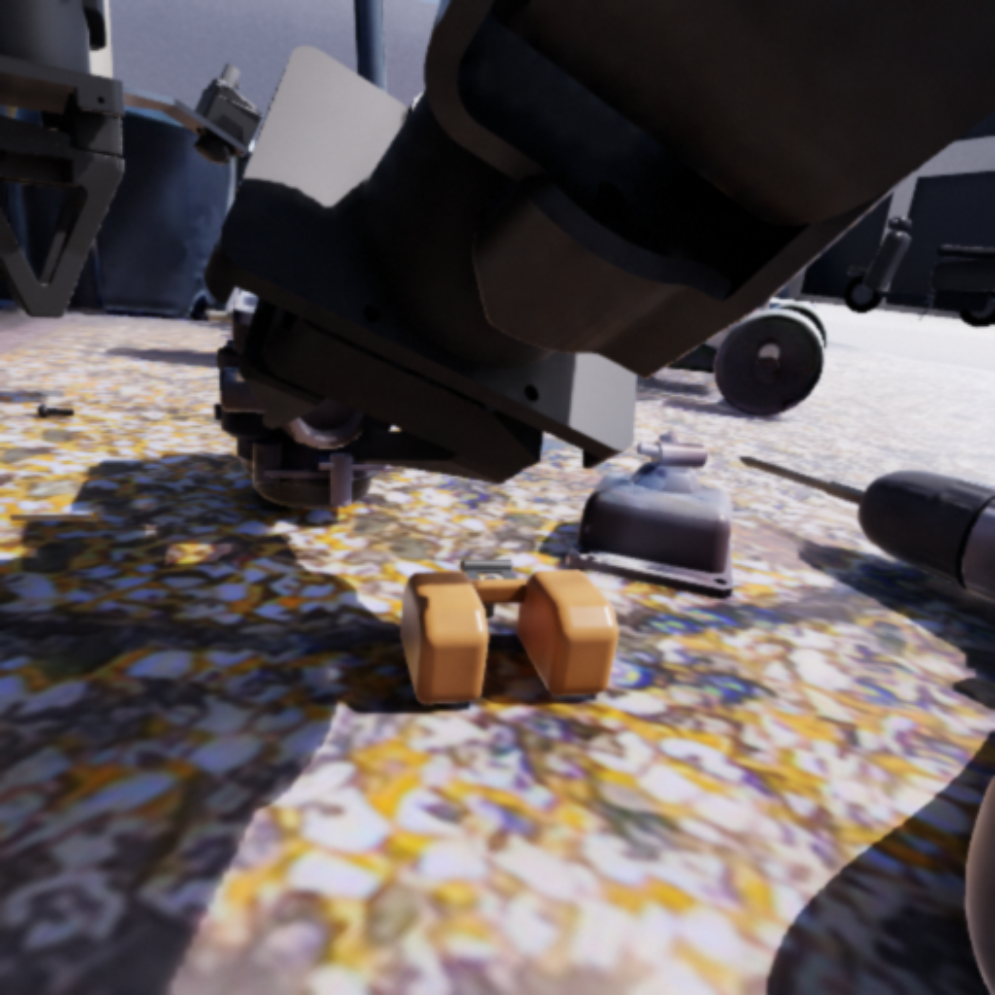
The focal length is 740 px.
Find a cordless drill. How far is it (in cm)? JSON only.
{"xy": [959, 550], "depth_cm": 26.1}
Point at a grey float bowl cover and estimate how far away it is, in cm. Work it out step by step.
Pixel: (632, 537)
Endpoints: (592, 492), (730, 523)
Size in pixels = √((730 − 592)² + (523 − 492)²) = 141 px
Physical size ≈ 5.0 cm
Distance from the camera = focal length × physical size ÷ size in pixels = 740 × 5.0 ÷ 141 = 26.2 cm
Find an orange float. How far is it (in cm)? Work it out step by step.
Pixel: (434, 611)
Endpoints: (400, 635), (615, 621)
Size in pixels = √((615 − 400)² + (635 − 621)²) = 215 px
Physical size ≈ 5.4 cm
Distance from the camera = focal length × physical size ÷ size in pixels = 740 × 5.4 ÷ 215 = 18.6 cm
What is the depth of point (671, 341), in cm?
14.5
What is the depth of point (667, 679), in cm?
19.9
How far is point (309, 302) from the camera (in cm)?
14.2
